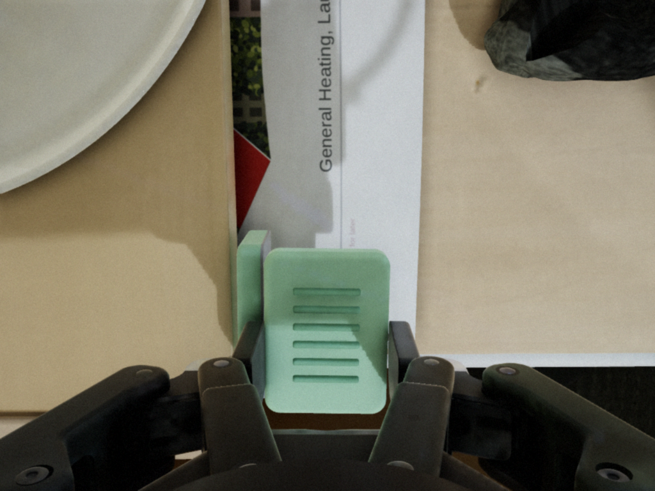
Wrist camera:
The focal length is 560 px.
distance the spot at pixel 332,298 to the mint-green rounded block at 313,290 = 7 mm
estimated depth of the spot at pixel 566,119 = 243 mm
the mint-green rounded block at 313,290 camera depth = 182 mm
camera depth of the spot at pixel 336,51 = 233 mm
farther from camera (the spot at pixel 68,434 vs the spot at pixel 494,135) = the spot at pixel 494,135
distance from camera to the spot at pixel 420,184 = 242 mm
the spot at pixel 166,112 observed depth = 210 mm
